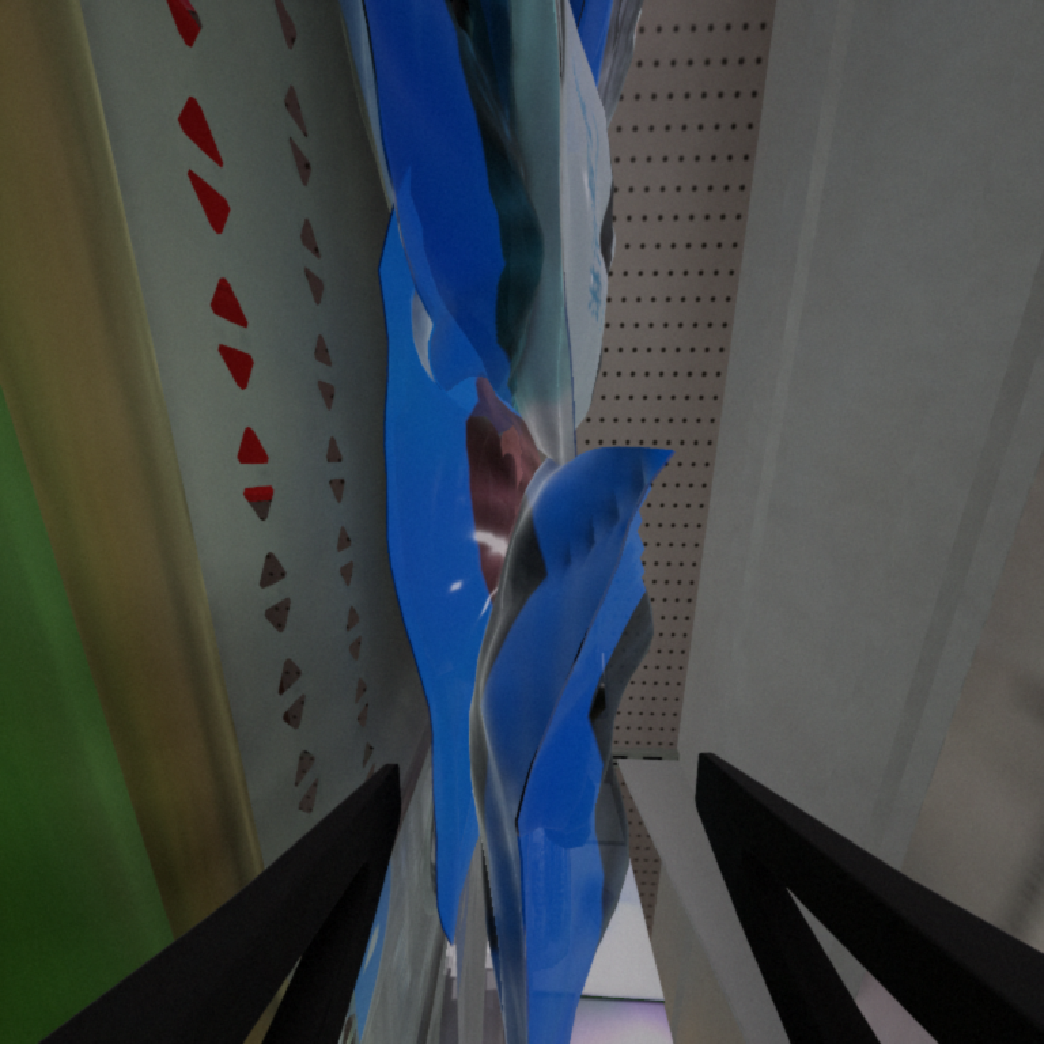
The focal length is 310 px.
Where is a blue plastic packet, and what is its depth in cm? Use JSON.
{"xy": [547, 625], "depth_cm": 6.1}
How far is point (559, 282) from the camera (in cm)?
10.1
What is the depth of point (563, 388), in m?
0.079
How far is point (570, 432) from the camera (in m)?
0.078
